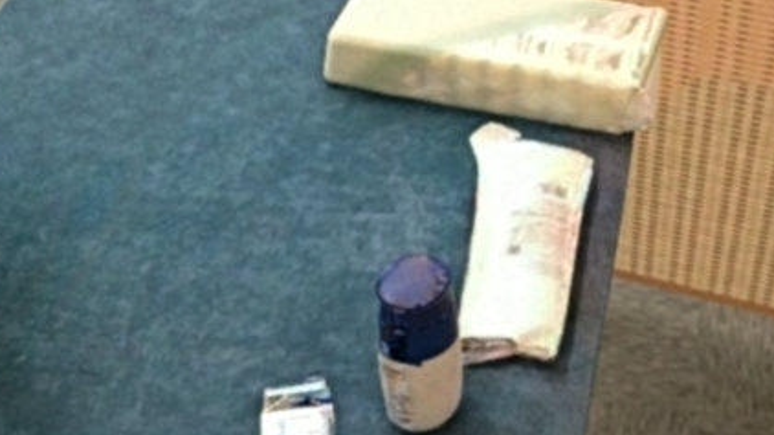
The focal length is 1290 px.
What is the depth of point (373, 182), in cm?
123.6
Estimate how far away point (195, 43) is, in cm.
137.7
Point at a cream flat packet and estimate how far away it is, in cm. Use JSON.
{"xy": [541, 195], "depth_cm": 119.3}
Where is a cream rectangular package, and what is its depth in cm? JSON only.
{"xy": [510, 24], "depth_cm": 127.6}
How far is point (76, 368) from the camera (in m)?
1.10
